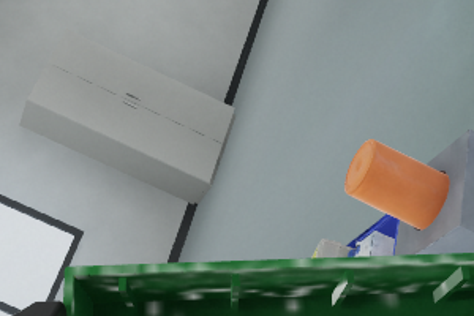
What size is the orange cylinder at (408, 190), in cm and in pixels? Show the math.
True size ≈ 7.7 cm
Opposite edges: (350, 162), (442, 206)
Size in pixels = √((442 − 350)² + (206 − 162)²) = 102 px
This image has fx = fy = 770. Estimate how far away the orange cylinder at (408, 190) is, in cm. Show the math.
Distance = focal length × true size ÷ size in pixels = 770 × 7.7 ÷ 102 = 58.1 cm
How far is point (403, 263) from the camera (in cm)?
10.6
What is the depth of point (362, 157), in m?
0.599
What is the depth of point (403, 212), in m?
0.584
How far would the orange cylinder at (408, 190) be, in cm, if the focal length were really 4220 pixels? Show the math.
Distance = focal length × true size ÷ size in pixels = 4220 × 7.7 ÷ 102 = 318.6 cm
